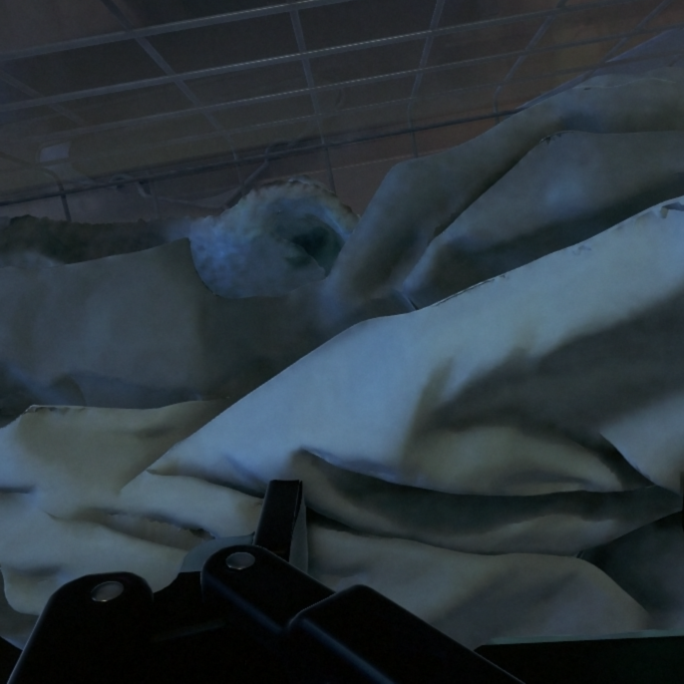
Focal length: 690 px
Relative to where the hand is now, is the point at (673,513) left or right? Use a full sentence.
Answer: To bring the tool in line with the point at (673,513), nudge it right.
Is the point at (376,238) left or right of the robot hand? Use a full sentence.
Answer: For alignment with the point at (376,238), the direction of travel is left.
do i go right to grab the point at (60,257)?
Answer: no
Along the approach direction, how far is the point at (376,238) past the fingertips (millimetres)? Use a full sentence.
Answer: Projected onto the approach axis, the distance from the fingertips to the point at (376,238) comes to 23 mm.
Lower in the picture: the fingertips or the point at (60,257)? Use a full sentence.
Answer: The fingertips are lower in the picture.
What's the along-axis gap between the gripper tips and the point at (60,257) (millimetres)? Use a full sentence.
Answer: The along-axis distance from the fingertips to the point at (60,257) works out to 98 mm.
